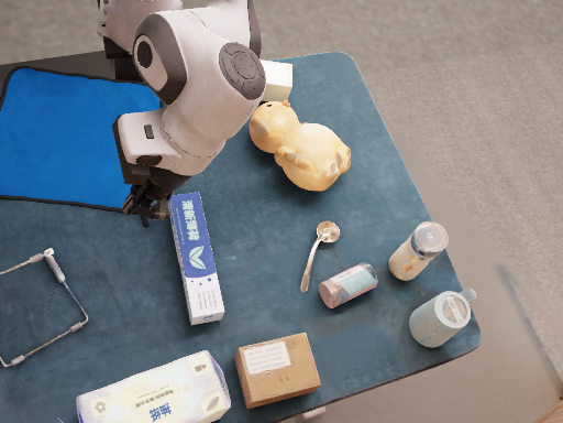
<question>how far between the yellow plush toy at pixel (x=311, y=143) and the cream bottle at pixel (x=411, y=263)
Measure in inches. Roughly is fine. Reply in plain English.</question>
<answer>Between the yellow plush toy at pixel (x=311, y=143) and the cream bottle at pixel (x=411, y=263), the distance is 11 inches.</answer>
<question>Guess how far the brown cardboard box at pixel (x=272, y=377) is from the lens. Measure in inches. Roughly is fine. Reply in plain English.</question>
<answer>The brown cardboard box at pixel (x=272, y=377) lies at roughly 41 inches from the camera.</answer>
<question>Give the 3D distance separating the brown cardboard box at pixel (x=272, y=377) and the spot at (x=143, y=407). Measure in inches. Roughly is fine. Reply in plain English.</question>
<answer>The distance from the brown cardboard box at pixel (x=272, y=377) to the spot at (x=143, y=407) is 8 inches.</answer>
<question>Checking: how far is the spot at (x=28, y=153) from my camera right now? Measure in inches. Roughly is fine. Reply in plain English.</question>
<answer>The camera sees the spot at (x=28, y=153) at a depth of 47 inches.</answer>
